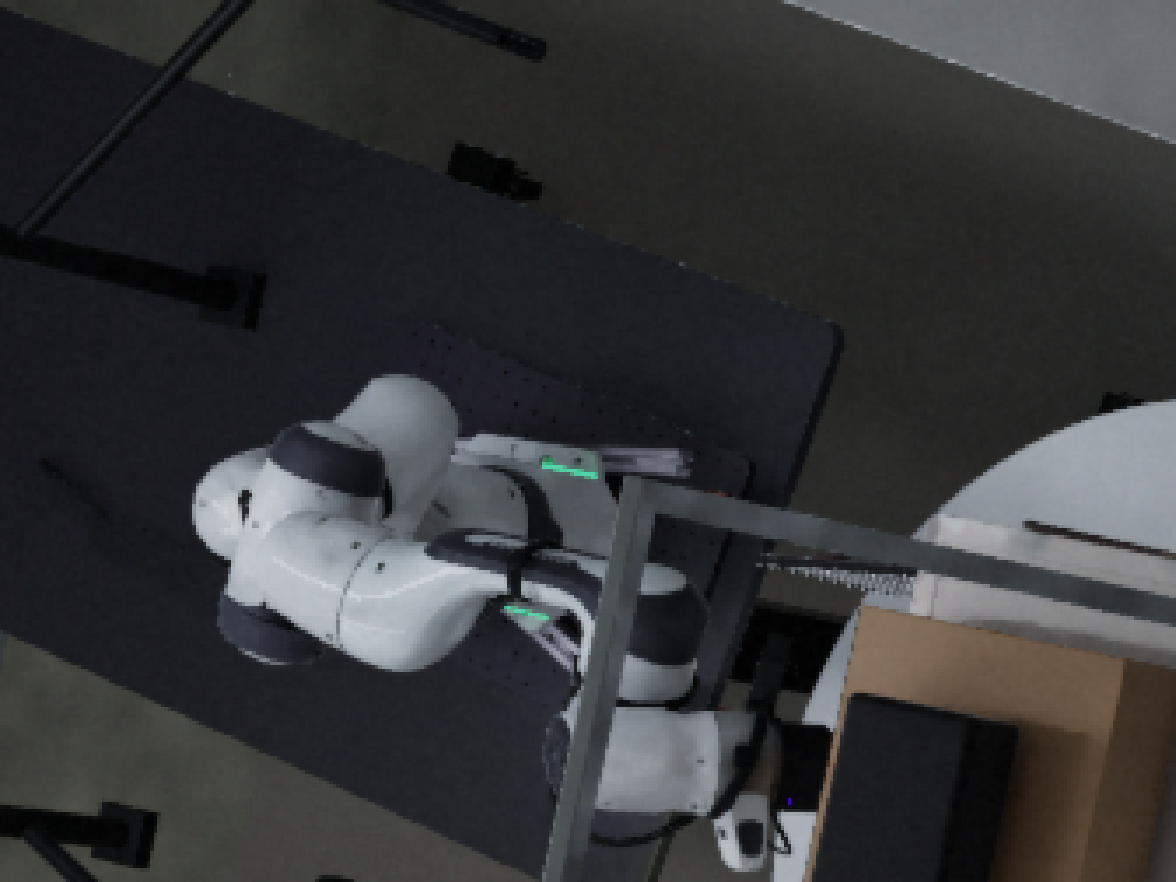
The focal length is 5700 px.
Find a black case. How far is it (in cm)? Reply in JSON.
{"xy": [880, 831], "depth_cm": 440.5}
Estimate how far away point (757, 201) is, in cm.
660.2
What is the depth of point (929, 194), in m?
6.48
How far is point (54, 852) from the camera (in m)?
5.75
